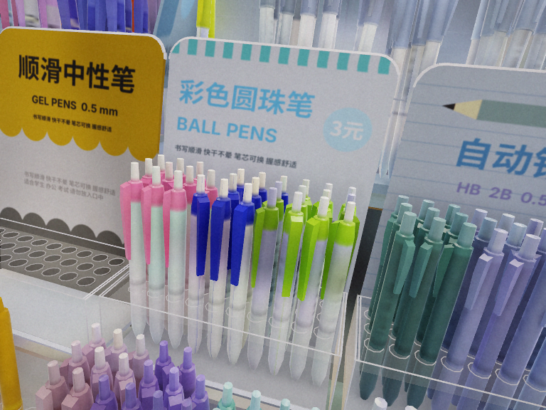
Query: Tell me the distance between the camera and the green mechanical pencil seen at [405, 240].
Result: about 7.7 in
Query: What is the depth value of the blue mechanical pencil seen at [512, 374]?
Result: about 8.1 in
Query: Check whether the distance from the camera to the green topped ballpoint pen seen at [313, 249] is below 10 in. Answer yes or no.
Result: yes
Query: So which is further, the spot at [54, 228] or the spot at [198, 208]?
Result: the spot at [54, 228]
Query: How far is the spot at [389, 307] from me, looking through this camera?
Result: about 8.3 in
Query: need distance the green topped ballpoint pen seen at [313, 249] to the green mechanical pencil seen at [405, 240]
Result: about 2.1 in
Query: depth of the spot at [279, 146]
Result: about 10.2 in
